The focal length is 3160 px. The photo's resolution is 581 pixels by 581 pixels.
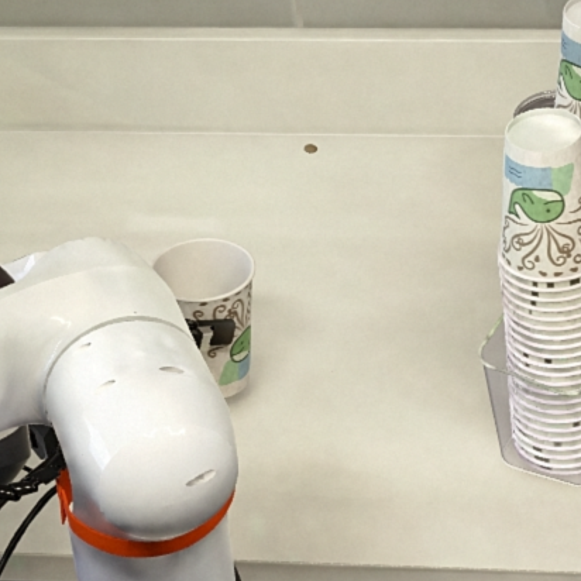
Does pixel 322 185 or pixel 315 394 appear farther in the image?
pixel 322 185

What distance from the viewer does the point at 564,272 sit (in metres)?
2.446

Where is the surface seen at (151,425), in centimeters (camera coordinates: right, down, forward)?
(-8.8, 8.5, 200.3)

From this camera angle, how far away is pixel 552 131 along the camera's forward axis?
2420 millimetres

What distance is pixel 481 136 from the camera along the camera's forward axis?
9.691 ft

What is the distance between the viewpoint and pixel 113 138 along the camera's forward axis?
9.878ft

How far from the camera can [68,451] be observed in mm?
2051

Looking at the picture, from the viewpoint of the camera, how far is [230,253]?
264.9 centimetres

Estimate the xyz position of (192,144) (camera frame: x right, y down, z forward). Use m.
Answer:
(-0.093, -0.138, 2.991)

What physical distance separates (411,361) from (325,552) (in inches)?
9.62

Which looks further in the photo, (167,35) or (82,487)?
(167,35)

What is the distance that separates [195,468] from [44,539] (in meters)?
0.585

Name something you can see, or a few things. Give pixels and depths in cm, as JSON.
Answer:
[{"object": "container", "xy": [529, 408], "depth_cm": 251.9}]

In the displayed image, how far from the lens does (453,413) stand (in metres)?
2.643

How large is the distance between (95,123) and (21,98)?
0.241 ft

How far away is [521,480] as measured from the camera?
2.568m

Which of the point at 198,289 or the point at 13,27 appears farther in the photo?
the point at 13,27

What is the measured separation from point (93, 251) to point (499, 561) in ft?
1.698
